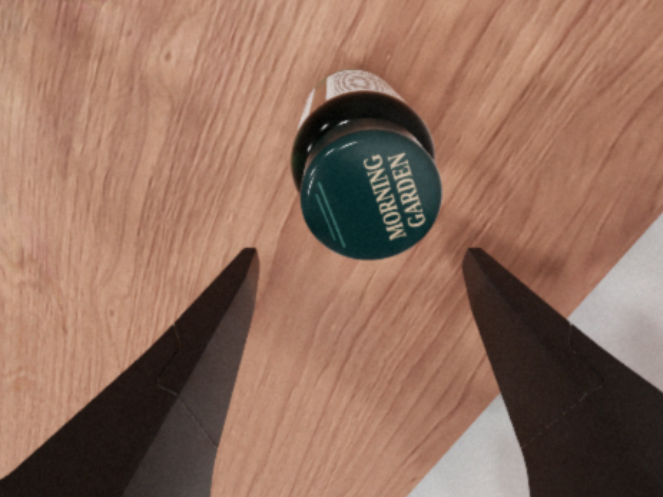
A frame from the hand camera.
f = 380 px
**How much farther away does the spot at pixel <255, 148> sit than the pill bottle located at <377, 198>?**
4.0 inches more distance.

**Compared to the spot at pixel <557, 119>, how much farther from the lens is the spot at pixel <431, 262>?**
The spot at pixel <431, 262> is 1.9 inches farther back.

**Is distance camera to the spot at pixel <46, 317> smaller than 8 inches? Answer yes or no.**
no

